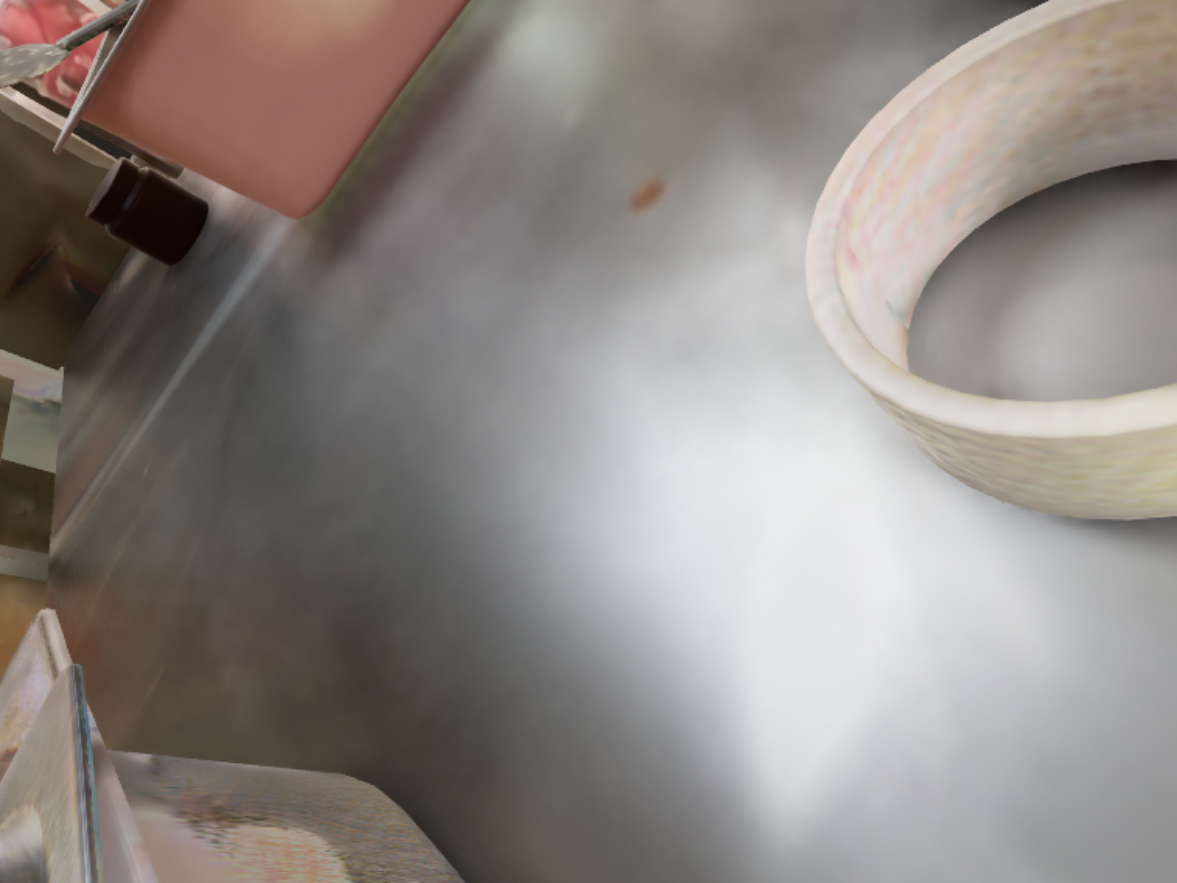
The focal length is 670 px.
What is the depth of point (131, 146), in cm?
87.7
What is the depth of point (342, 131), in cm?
45.9
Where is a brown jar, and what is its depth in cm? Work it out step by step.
Pixel: (129, 210)
Edges: (129, 245), (167, 178)
Apparent span = sqrt((167 - 129)^2 + (245 - 178)^2) = 77 px
Physical span: about 8.1 cm
Distance from the camera = focal length * physical span / apparent span = 670 * 8.1 / 77 = 70.5 cm
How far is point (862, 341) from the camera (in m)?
0.125
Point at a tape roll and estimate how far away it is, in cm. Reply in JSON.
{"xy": [1009, 95], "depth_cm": 13.9}
